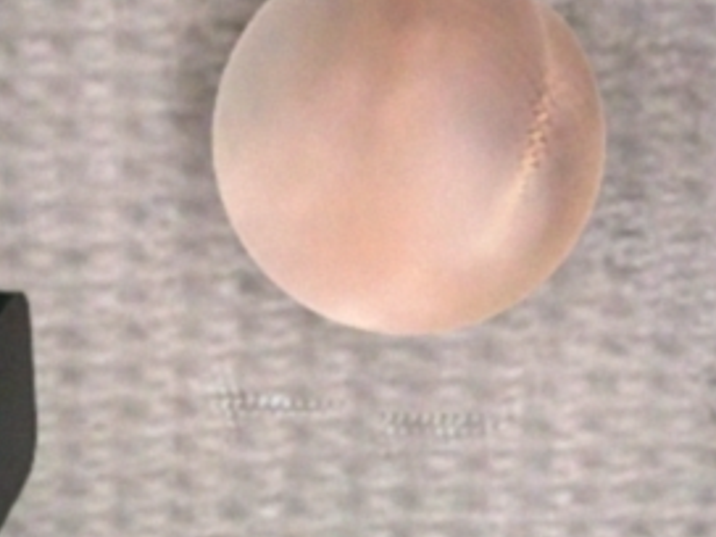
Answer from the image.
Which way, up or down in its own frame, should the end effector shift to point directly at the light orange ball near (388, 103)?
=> Up.
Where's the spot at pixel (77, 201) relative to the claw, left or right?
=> Left.
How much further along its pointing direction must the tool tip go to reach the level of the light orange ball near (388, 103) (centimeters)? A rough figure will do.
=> 4 cm.
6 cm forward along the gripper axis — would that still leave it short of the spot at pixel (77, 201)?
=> Yes.
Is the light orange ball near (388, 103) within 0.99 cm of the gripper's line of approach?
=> No.
